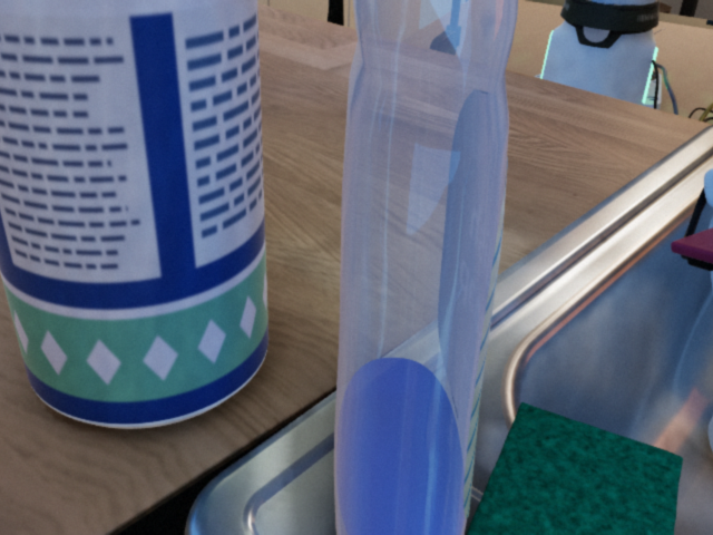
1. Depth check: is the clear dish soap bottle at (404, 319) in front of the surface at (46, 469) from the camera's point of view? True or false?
True
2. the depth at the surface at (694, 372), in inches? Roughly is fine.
Approx. 23 inches
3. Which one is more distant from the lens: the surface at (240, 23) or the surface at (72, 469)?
The surface at (72, 469)
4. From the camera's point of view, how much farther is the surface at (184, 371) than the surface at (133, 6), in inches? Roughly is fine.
Approx. 3 inches
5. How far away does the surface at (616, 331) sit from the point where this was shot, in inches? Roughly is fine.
Approx. 17 inches
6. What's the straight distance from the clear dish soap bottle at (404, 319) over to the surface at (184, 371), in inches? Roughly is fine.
Approx. 6 inches
